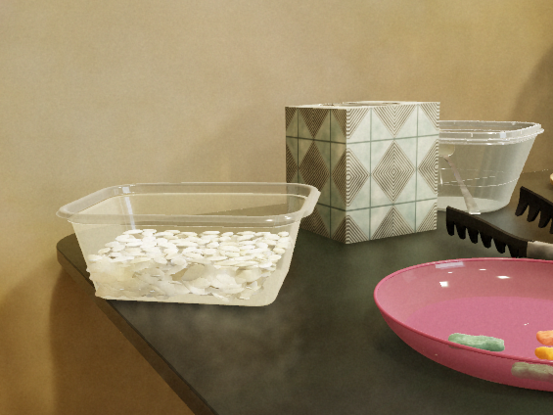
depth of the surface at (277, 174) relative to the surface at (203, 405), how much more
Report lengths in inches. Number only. 20
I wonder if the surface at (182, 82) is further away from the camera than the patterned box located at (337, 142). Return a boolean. true
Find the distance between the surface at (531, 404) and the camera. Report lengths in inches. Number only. 14
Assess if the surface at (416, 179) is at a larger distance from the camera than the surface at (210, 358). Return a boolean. true
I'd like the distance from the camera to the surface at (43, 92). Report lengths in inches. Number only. 29
